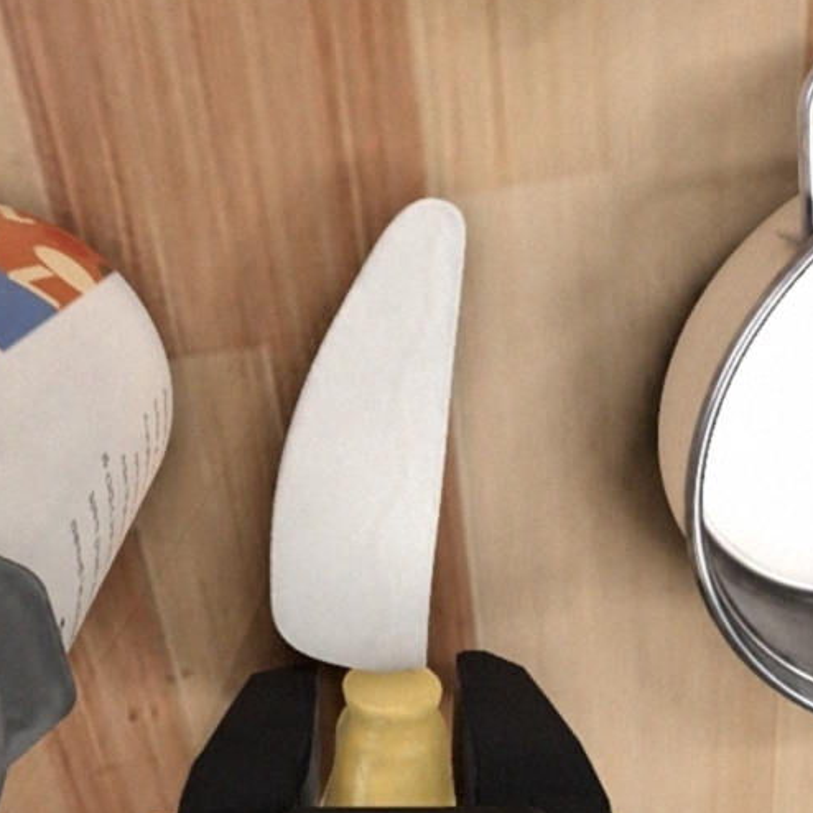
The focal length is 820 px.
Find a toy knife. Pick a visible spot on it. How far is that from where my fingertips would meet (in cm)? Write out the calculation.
Where the fingertips would meet: pixel (385, 709), depth ≈ 15.3 cm
Toy knife: pixel (329, 588), depth ≈ 13.1 cm
Forward = object depth - fingertip depth = 13.1 - 15.3 = -2.2 cm
Right of the fingertips ≈ -1.0 cm
Down from the fingertips ≈ -2.7 cm
Total distance = √(forward² + right² + down²) = √((-2.2)² + (-1.0)² + (-2.7)²) = 3.6 cm
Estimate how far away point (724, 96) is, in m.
0.127
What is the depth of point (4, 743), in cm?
6.8
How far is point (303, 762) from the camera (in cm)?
12.0
